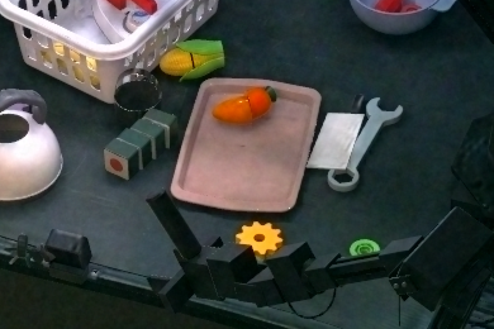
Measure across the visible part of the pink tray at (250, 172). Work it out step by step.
Physical span: about 15.2 cm
Edges: (186, 130), (307, 158)
Span in the image = sqrt((307 - 186)^2 + (158 - 130)^2) = 124 px
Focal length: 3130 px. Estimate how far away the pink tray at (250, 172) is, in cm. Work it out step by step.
Distance = focal length * physical span / span in the image = 3130 * 15.2 / 124 = 383.7 cm
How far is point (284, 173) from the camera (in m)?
3.707
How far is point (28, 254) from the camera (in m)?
3.614
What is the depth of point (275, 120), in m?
3.778
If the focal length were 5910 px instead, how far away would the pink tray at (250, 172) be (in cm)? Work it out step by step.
Distance = focal length * physical span / span in the image = 5910 * 15.2 / 124 = 724.5 cm
